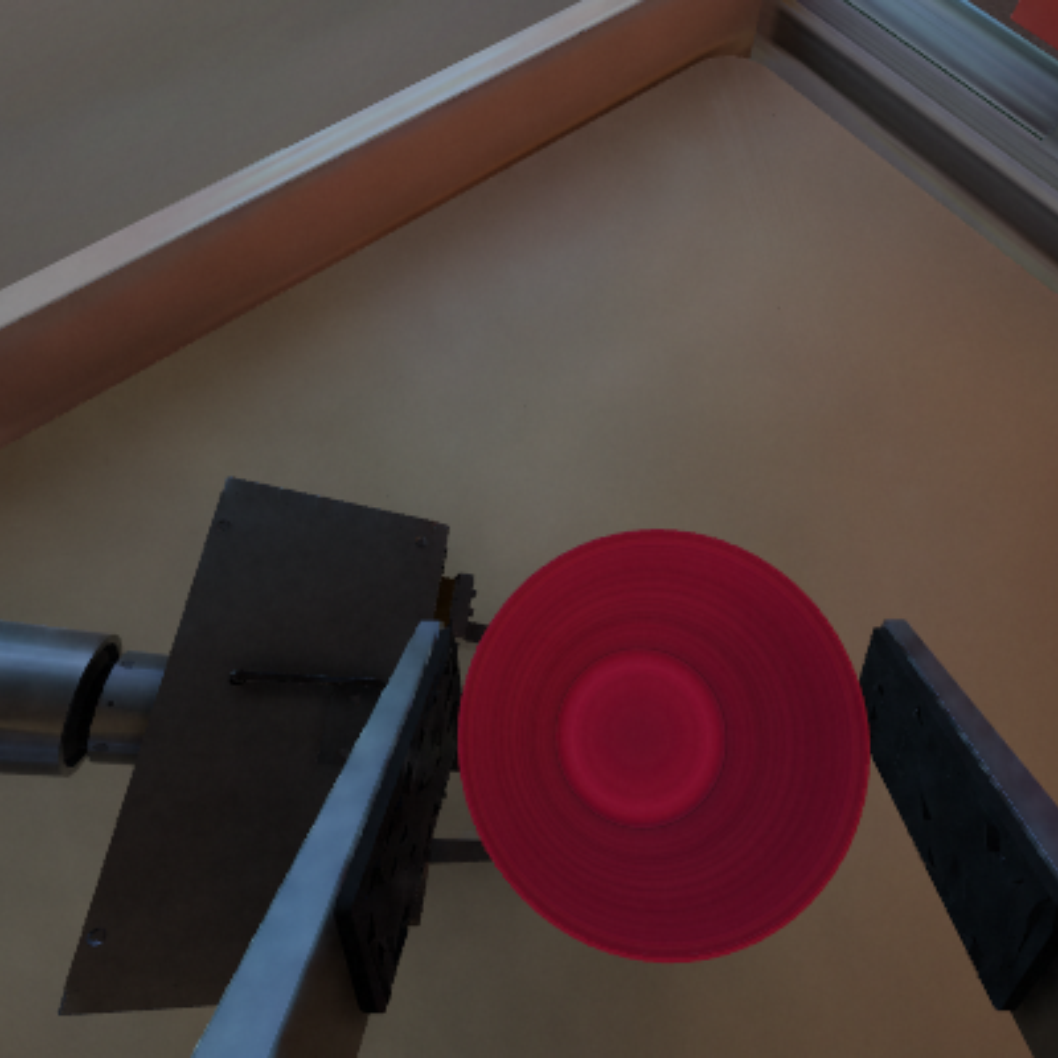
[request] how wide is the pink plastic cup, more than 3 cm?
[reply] Yes.
